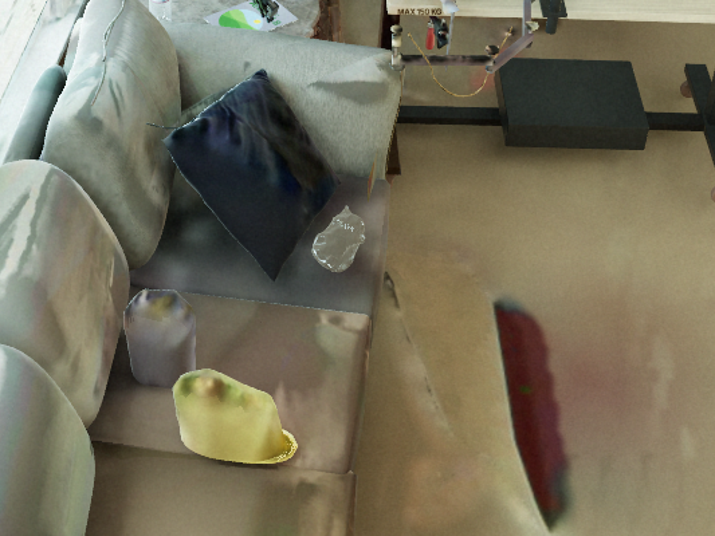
Roughly how far is the spot at pixel (649, 123) from the dark pillow located at (263, 156) in the actual scene? -> 1.61 m
How much distance separates the camera from the clear bag located at (342, 247)? -> 4.27 m
depth from camera for the dark pillow located at (263, 156) -> 4.25 m
Camera-to-grey rounded block located at (149, 334) range? -> 3.81 m
Now find how far the spot at pixel (238, 223) is from the clear bag located at (342, 247). -> 0.29 m
